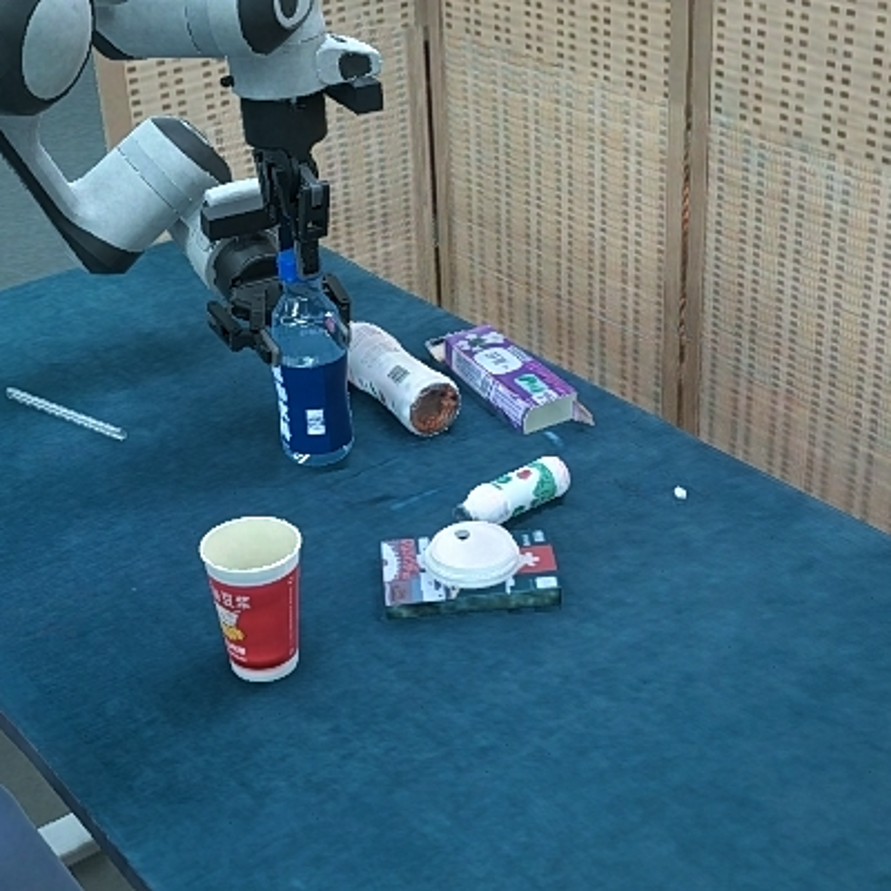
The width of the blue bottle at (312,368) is 0.07 m.
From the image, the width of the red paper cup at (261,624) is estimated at 0.07 m.
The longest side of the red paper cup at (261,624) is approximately 0.13 m.
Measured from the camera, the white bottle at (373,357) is 1.64 m away.
